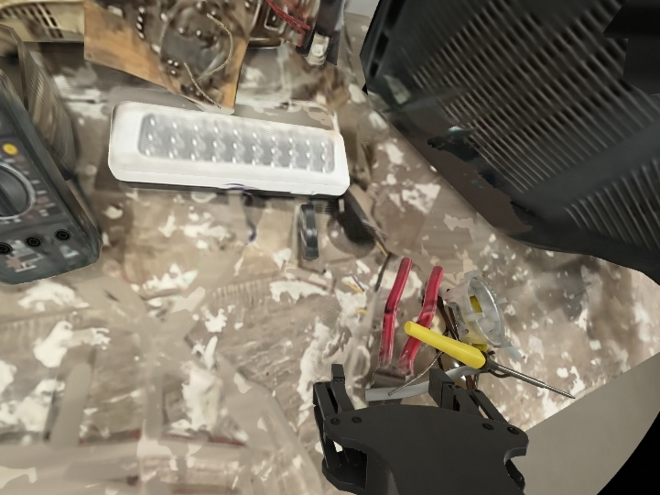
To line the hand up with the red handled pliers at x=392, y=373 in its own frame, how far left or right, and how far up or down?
right by 3.3 cm, then down by 4.5 cm
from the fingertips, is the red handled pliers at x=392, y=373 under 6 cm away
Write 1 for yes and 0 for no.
0
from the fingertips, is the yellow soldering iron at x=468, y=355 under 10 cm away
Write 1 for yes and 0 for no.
0
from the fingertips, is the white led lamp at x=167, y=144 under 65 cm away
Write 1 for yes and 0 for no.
1
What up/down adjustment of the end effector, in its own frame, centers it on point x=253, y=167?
up by 18.0 cm
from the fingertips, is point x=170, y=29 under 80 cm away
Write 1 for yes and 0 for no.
1
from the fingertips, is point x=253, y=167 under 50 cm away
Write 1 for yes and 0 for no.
1
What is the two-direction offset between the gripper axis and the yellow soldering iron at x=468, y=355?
right by 11.4 cm, then down by 2.3 cm
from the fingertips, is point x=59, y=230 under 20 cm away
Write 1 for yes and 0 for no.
0
